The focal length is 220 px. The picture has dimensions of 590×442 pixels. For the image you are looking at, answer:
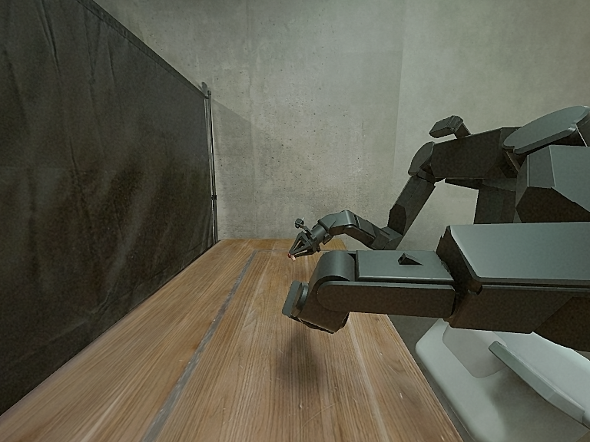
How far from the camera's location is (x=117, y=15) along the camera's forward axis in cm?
119.6

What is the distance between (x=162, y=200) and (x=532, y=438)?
123.6 cm

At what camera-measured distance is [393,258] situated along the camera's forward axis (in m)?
0.282

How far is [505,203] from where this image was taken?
0.624 m

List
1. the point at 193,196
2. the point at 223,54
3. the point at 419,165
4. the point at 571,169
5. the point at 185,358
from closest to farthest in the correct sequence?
the point at 571,169
the point at 185,358
the point at 419,165
the point at 193,196
the point at 223,54

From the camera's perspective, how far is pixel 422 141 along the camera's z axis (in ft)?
3.994

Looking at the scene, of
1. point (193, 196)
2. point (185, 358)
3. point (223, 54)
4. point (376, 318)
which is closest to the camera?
point (185, 358)

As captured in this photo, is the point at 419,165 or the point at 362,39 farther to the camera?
the point at 362,39

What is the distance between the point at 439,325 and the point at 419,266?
0.678m

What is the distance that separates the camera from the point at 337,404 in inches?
14.72

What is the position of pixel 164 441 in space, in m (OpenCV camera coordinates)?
(-0.194, 0.328, 0.323)

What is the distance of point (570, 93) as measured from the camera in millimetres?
1126

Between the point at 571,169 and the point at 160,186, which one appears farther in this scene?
the point at 160,186

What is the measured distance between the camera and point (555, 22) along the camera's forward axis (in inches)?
42.13

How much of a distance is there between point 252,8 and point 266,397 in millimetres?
1631

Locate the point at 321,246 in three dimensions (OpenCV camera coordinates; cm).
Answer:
(14.7, 14.2, 120.4)

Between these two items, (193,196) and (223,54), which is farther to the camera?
(223,54)

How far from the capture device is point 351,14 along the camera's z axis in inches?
44.15

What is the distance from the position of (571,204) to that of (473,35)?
1.351m

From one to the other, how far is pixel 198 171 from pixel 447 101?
1.377 meters

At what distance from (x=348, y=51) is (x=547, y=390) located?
1.444m

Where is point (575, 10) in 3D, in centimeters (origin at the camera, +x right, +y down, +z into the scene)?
(136.1, -102.2, 105.5)

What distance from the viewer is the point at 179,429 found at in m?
0.339
